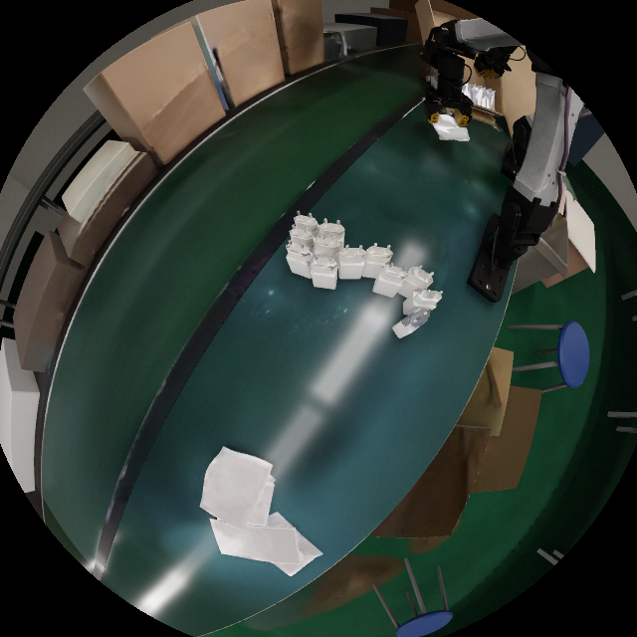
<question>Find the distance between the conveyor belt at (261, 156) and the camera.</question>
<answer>About 17.9 inches</answer>
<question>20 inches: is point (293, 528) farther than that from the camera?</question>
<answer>No</answer>
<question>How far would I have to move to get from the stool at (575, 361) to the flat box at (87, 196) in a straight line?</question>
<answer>About 72.1 inches</answer>
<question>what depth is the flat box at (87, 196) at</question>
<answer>About 14.1 inches</answer>
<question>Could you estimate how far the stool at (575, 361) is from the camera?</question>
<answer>About 22.2 inches</answer>
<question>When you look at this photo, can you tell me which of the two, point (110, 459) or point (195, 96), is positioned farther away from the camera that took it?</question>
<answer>Point (195, 96)</answer>
